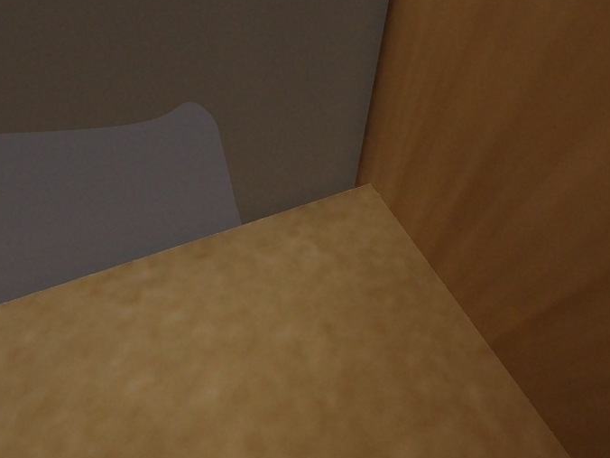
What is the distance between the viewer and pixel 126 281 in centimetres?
14.4

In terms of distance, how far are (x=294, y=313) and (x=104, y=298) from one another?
8.2cm

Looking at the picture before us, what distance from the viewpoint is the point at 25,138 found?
109 mm

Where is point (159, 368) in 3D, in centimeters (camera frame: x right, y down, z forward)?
(-5.6, 5.3, 12.3)

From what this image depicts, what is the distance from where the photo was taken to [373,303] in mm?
137

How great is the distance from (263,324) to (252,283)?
2.0cm

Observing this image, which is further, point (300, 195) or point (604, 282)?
point (300, 195)

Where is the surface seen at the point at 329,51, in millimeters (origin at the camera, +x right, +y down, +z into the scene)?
(10, -70, 126)

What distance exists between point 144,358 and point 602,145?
0.515 ft

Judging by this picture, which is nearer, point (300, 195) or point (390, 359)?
point (390, 359)

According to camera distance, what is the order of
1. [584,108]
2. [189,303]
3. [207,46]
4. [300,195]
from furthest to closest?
[300,195], [189,303], [207,46], [584,108]

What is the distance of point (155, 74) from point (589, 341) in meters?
0.156

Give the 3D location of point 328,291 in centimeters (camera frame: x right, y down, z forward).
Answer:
(1.0, 2.8, 14.1)

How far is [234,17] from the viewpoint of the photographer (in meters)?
0.105

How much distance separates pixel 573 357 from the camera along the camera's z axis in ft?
0.302

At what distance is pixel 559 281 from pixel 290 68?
11.7 centimetres

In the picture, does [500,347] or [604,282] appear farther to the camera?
[500,347]

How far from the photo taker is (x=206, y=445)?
4.27 inches

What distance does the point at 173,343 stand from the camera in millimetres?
128

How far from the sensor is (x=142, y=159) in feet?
0.429

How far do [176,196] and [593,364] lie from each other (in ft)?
0.547

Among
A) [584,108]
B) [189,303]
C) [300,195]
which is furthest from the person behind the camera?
[300,195]

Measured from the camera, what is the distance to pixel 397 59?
125mm
